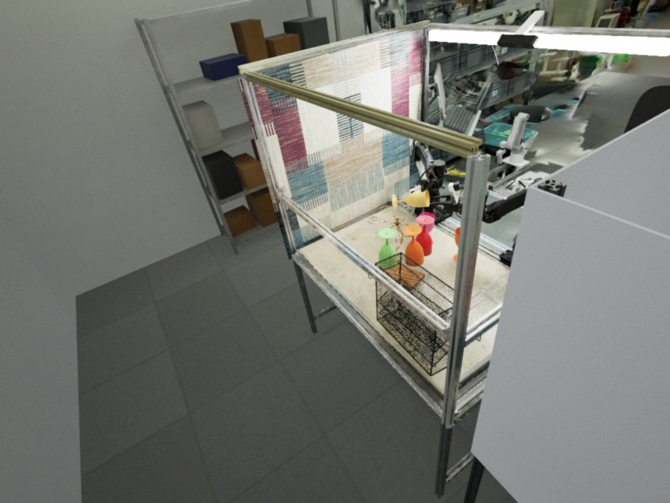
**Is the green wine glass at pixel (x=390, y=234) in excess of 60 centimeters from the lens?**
Yes.

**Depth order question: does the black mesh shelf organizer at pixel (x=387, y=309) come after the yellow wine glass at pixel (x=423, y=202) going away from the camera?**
No.

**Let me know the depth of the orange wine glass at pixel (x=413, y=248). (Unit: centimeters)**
150 centimeters.

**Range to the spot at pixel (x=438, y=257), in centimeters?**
183 centimeters.

